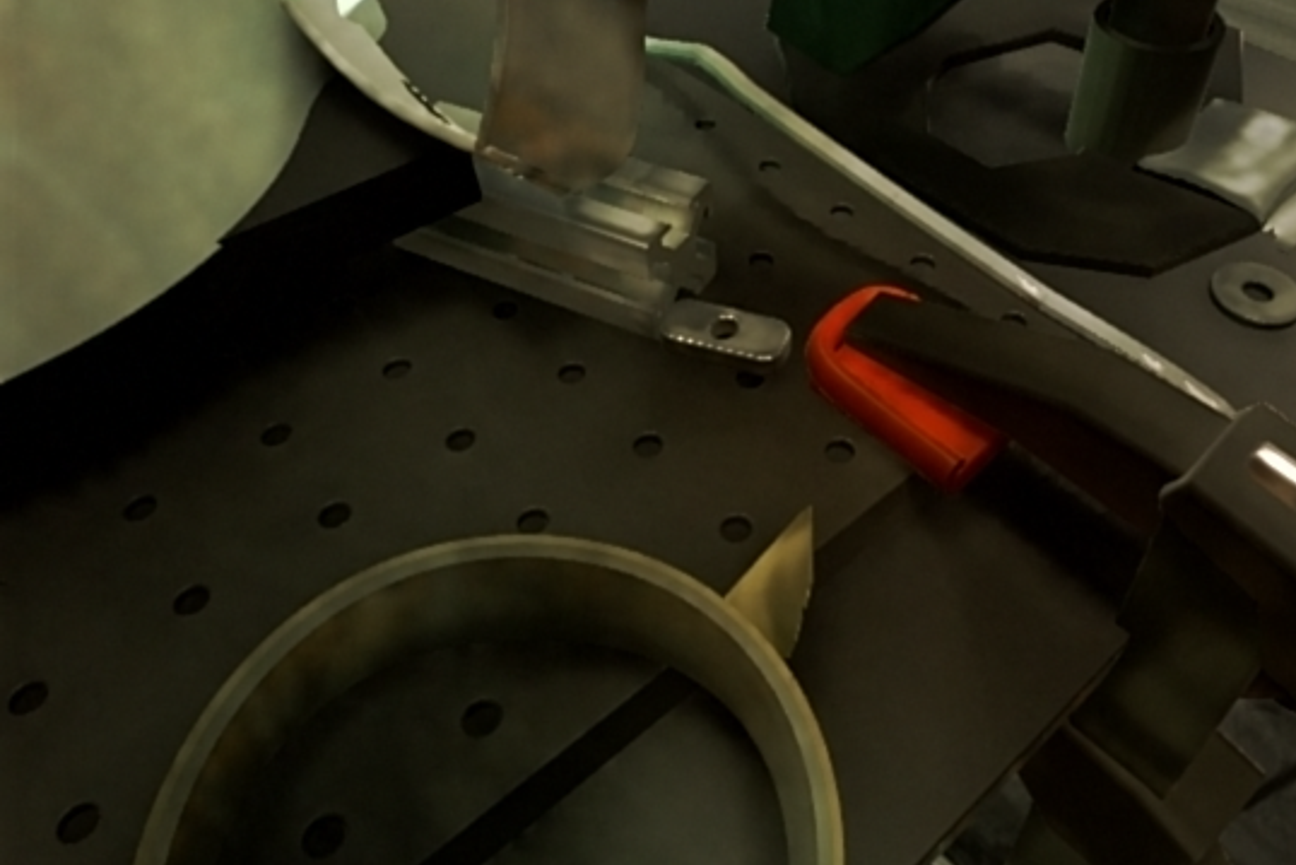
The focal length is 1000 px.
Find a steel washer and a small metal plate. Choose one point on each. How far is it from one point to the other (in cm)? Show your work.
Steel washer: pixel (1224, 295), depth ≈ 22.7 cm
Small metal plate: pixel (694, 331), depth ≈ 20.1 cm
Gap in the image plane ≈ 11.9 cm
Depth gap = 22.7 − 20.1 = 2.6 cm
Straight-line distance = √(gap in the image plane² + depth gap²) = √(11.9² + 2.6²) = 12.2 cm
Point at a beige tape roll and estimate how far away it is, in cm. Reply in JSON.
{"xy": [641, 605], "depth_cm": 14.3}
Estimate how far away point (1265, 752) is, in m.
1.000
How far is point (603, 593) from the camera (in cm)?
14.3
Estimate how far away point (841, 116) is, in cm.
27.8
